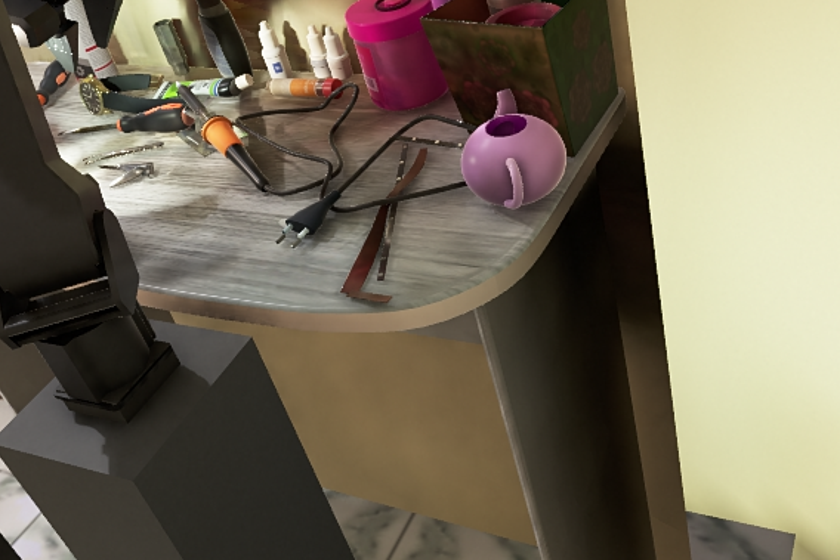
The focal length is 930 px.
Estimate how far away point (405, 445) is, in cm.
153.1
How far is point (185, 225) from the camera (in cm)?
86.9
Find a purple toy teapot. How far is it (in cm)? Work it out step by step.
Pixel: (525, 144)
Endpoints: (477, 196), (543, 121)
Span in pixels = √((543 - 477)² + (196 - 121)²) = 100 px
Actual span ≈ 8.4 cm
Depth = focal length · actual span / span in pixels = 930 · 8.4 / 100 = 78.1 cm
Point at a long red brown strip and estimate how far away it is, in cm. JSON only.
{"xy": [358, 271], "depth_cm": 75.3}
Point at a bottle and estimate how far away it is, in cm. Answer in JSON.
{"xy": [218, 40], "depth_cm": 107.1}
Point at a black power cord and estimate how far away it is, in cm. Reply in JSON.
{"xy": [311, 219], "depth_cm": 80.6}
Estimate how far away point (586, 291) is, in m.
0.999
